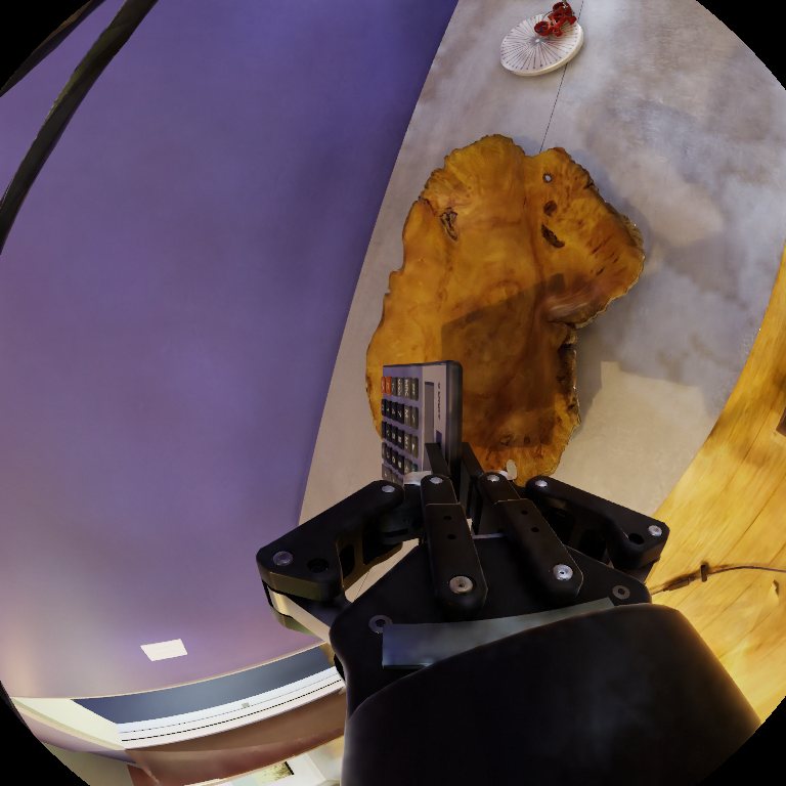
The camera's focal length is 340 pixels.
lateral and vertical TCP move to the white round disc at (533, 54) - 4.7in right, then 14.2in up
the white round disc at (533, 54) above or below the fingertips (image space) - above
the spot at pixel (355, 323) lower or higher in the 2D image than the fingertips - higher
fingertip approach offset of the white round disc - 5.1in
